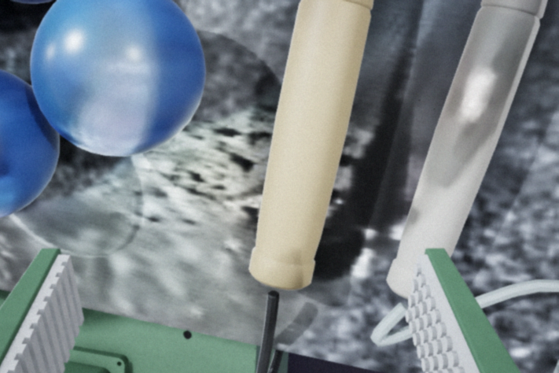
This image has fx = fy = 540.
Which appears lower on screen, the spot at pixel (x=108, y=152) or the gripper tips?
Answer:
The gripper tips
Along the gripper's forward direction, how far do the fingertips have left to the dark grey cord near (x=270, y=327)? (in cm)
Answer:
4.2cm
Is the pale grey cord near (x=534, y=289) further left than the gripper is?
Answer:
No
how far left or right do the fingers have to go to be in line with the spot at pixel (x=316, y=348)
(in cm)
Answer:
Right: 2.9cm
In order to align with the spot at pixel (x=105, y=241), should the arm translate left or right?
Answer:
Left
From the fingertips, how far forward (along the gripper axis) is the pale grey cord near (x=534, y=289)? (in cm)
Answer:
3.5cm
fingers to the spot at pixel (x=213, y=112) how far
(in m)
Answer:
0.097m
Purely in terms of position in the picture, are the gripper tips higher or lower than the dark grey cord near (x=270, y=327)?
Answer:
Higher
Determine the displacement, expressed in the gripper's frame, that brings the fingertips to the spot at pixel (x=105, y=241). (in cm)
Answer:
Left: 6.7cm, down: 5.6cm and forward: 8.4cm
